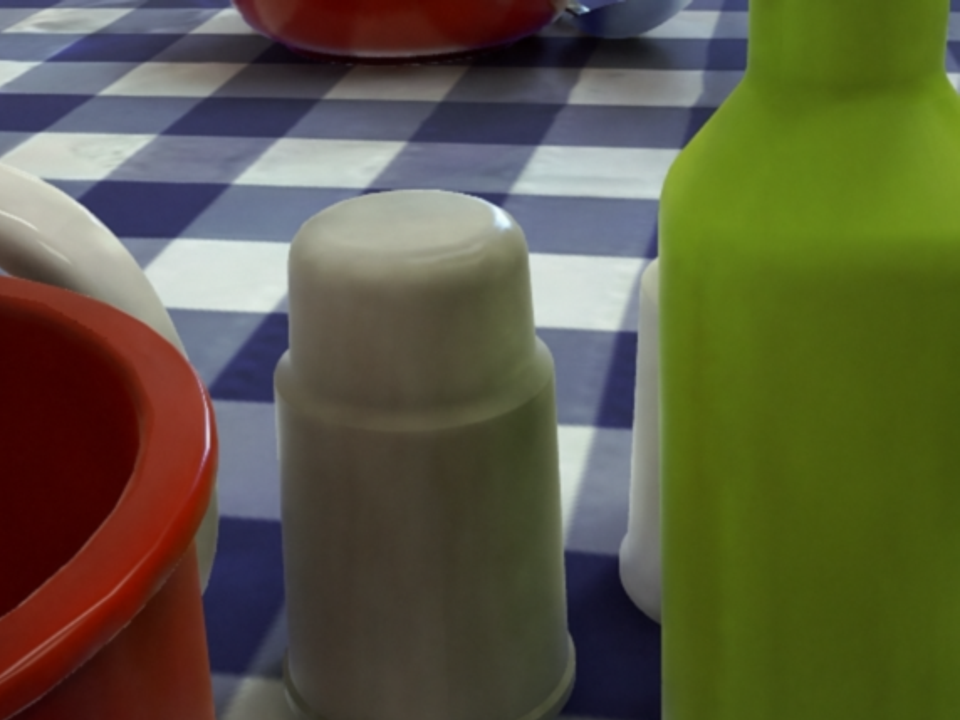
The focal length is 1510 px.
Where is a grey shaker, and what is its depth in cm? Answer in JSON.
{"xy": [383, 475], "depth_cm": 18.8}
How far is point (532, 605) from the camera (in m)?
0.203
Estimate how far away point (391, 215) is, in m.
0.192
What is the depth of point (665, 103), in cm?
48.2
